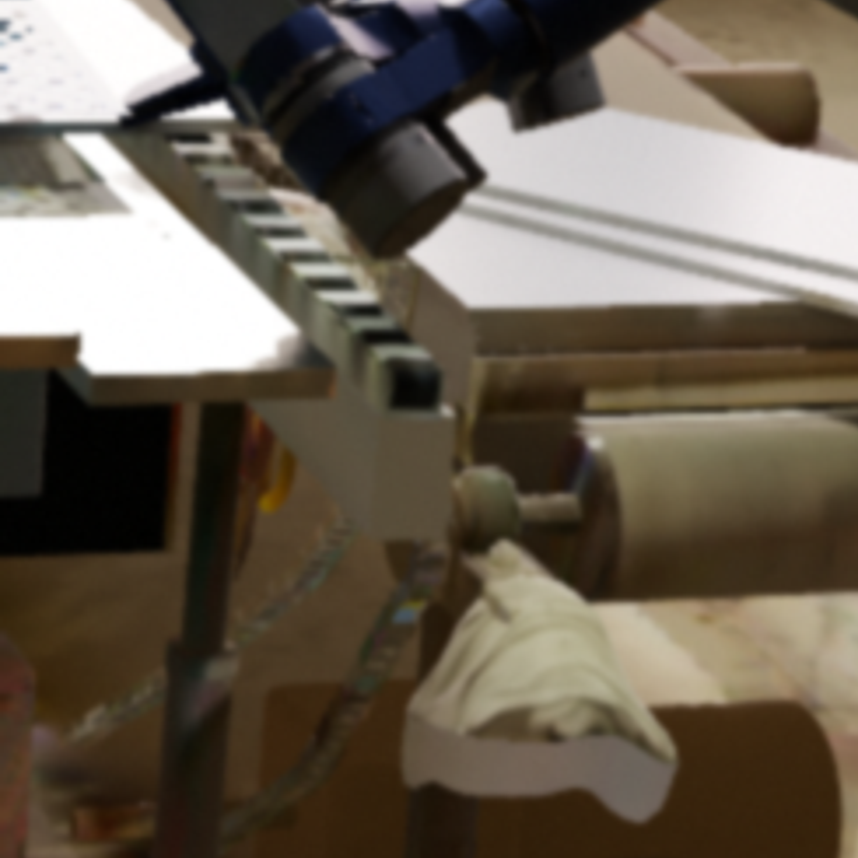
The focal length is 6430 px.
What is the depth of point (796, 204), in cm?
424.5
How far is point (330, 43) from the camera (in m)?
3.249
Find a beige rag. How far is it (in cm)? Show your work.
Pixel: (464, 723)
Edges: (533, 794), (566, 585)
Size in the image = sqrt((566 - 533)^2 + (794 - 585)^2) = 212 px
Real size ≈ 13.0 cm
Depth = focal length * real size / size in the image = 6430 * 13.0 / 212 = 394.3 cm
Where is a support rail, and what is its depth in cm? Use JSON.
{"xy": [348, 436], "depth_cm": 340.1}
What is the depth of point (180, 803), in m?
3.729
